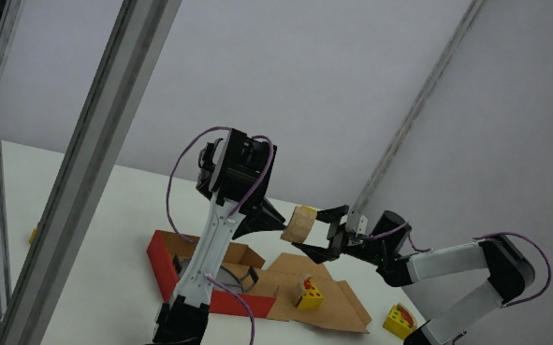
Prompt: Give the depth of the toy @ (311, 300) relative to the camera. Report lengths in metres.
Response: 1.67

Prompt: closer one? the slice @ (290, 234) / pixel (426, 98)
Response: slice @ (290, 234)

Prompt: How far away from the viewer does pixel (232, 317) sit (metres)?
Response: 1.52

